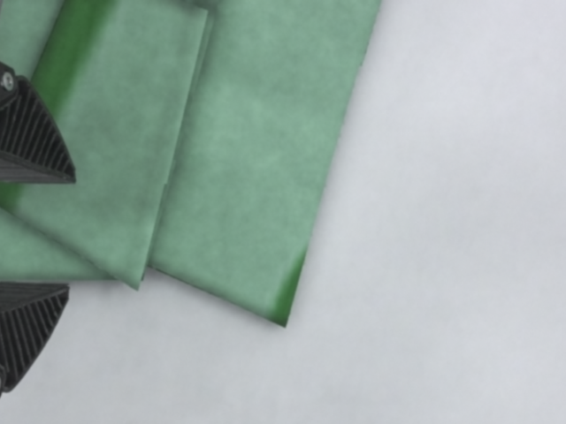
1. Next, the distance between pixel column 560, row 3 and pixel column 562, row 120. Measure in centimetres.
6.2
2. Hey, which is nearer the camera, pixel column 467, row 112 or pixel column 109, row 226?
pixel column 109, row 226
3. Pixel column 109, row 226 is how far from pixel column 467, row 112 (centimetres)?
19.3
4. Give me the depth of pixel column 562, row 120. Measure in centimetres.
29.9
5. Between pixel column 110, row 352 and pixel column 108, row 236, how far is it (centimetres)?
6.4
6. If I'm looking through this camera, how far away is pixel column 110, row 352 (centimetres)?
25.3
